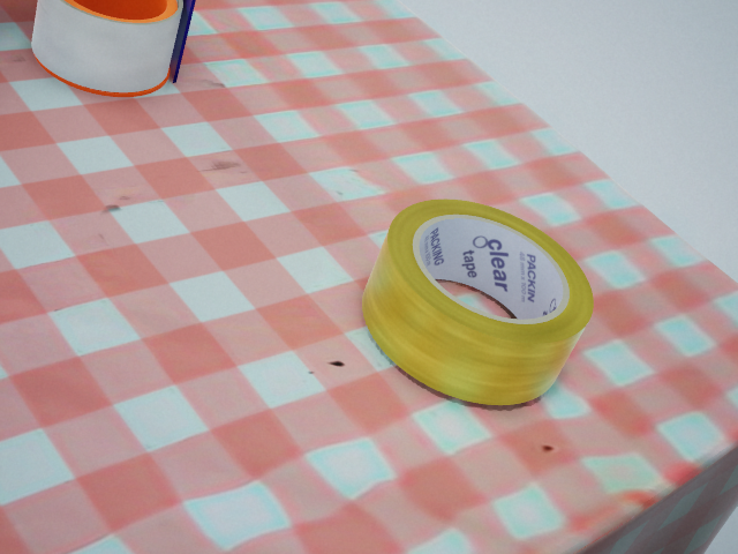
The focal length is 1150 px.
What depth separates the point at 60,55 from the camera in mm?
649

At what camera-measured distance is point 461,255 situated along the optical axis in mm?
618

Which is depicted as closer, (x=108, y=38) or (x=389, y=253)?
(x=389, y=253)

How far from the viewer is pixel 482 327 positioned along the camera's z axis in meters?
0.534

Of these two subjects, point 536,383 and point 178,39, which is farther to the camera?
point 178,39

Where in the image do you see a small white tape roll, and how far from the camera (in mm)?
[122,45], 643 mm

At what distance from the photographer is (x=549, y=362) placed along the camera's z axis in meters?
0.554

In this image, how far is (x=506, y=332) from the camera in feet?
1.759

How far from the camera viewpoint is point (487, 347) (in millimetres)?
535

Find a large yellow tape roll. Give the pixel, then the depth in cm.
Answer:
[504,361], 54.1 cm

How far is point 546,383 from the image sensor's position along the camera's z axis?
57.0 cm

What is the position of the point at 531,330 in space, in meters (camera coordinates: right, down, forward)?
(0.076, 0.025, 0.543)

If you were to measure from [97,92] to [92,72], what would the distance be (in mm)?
14

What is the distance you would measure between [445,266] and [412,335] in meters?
0.083

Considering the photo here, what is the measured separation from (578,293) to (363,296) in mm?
108

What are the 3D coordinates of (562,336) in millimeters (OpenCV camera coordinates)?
(92, 28, 548)

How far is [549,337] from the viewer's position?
1.784 ft

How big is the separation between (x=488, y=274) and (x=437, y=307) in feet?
0.312

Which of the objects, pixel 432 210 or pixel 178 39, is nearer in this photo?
pixel 432 210
